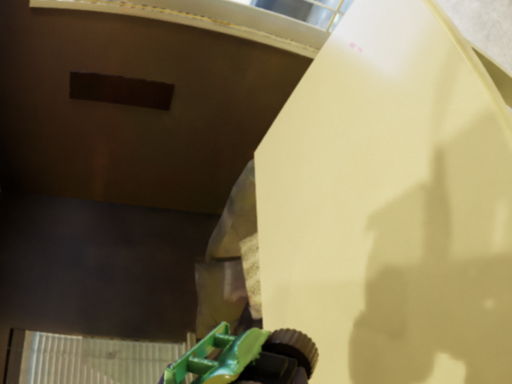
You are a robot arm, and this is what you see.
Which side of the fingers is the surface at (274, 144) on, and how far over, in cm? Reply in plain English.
The left-right offset of the surface at (274, 144) with respect to the end effector is 2.1 cm right.
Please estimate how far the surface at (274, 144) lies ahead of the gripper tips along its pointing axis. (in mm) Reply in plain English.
Counting only the direction the gripper points, the surface at (274, 144) is ahead of the jaw tips by 197 mm.
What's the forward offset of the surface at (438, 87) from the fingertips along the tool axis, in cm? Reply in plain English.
Ignoring sideways offset, the surface at (438, 87) is ahead of the fingertips along the gripper's pointing direction by 0.7 cm.
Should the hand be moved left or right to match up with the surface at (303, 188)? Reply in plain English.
Horizontally, the surface at (303, 188) is offset from the gripper to the right.
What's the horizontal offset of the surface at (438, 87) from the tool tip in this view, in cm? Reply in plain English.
For the fingers to line up with the surface at (438, 87), the hand should shift 9.5 cm right.
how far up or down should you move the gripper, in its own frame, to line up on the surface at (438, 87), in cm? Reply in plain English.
The up/down move of the end effector in its own frame that lines it up with the surface at (438, 87) is 13.7 cm up.
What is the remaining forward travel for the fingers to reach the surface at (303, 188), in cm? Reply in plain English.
The along-axis distance from the fingertips to the surface at (303, 188) works out to 12.6 cm.
